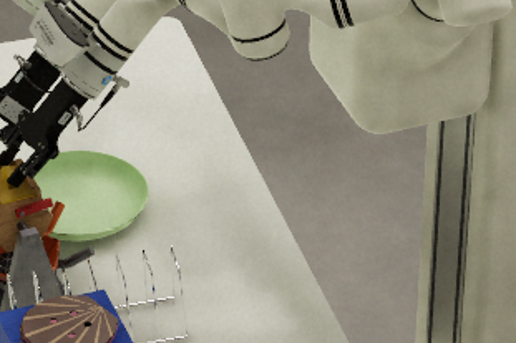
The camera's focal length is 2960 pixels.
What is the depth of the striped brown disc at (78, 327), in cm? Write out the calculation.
True size: about 11.6 cm
Opposite edges: (21, 327), (117, 327)
Size in pixels = 117 - 21 = 96 px
Distance = focal length * true size / size in pixels = 2960 * 11.6 / 96 = 357.7 cm
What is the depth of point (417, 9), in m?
3.543
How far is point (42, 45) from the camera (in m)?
3.648
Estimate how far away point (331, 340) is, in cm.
376.6
